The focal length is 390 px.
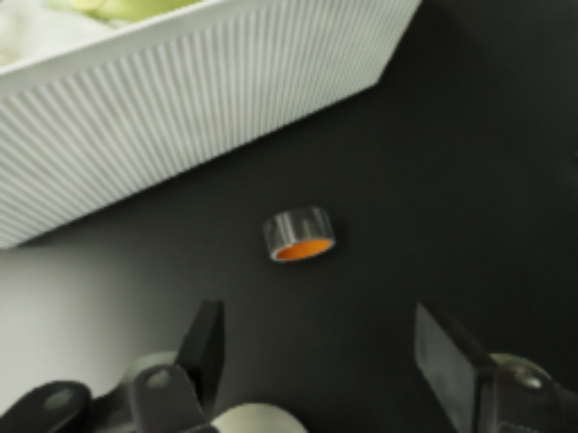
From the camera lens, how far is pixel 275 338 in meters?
0.28

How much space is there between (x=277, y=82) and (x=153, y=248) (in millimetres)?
155

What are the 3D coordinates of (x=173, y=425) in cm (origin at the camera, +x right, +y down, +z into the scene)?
(-2.1, 3.6, 7.5)

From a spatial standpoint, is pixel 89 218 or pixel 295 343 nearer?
pixel 295 343

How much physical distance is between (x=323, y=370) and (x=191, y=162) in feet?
0.59

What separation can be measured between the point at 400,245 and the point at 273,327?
11.4 centimetres

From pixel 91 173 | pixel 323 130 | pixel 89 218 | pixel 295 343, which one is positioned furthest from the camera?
pixel 323 130

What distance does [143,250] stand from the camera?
0.971 ft

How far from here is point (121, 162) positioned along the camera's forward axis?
0.26 meters

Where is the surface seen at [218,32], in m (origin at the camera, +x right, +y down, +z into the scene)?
(-0.038, -0.099, 0.194)

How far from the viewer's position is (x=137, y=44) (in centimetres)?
17.3

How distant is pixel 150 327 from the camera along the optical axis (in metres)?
0.28

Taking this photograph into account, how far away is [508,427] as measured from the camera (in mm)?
70

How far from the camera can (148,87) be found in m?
0.20

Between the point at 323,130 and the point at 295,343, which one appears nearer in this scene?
the point at 295,343

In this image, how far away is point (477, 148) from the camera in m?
0.34

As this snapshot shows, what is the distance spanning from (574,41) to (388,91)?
0.23 m
